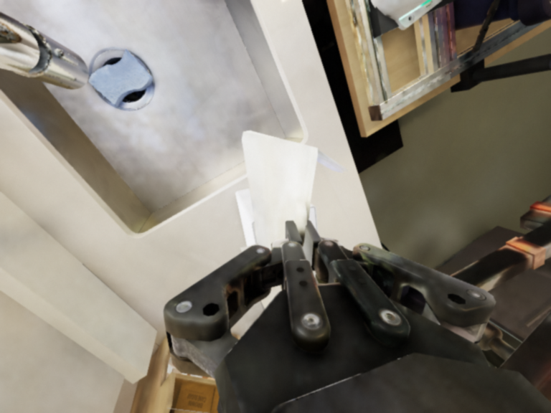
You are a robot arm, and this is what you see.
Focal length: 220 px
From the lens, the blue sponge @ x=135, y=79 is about 48.3 centimetres away.
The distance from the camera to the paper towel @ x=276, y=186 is 18.8 centimetres.
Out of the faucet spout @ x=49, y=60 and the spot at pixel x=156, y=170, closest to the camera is the faucet spout @ x=49, y=60.
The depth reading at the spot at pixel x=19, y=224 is 34.7 centimetres.
